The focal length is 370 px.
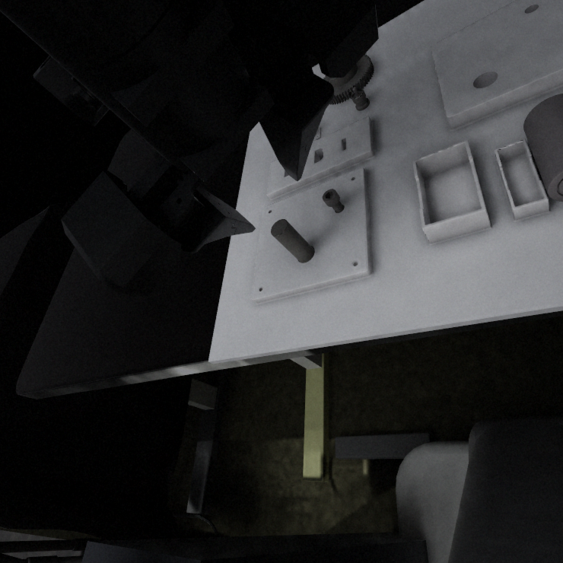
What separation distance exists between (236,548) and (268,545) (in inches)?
2.45

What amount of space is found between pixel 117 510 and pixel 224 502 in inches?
15.50

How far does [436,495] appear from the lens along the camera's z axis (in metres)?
0.670

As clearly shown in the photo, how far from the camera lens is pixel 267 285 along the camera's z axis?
328mm

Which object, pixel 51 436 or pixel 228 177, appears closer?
pixel 228 177

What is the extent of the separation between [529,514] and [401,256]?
207 millimetres

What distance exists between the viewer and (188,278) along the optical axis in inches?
16.91

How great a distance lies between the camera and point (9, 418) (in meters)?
0.736

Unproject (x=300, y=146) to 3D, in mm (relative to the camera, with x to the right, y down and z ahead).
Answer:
(11, -76, 211)

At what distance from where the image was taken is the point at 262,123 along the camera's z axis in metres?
0.227

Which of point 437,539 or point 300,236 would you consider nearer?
point 300,236

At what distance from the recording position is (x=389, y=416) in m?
0.998

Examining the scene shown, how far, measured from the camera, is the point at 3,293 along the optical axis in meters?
0.793

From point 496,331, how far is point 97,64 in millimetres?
1047

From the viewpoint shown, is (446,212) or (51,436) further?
(51,436)

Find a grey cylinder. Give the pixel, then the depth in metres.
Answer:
(278,228), 0.290 metres

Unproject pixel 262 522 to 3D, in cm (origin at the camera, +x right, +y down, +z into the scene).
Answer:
(-5.5, 68.8, 105.9)

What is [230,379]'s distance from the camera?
137.9 centimetres
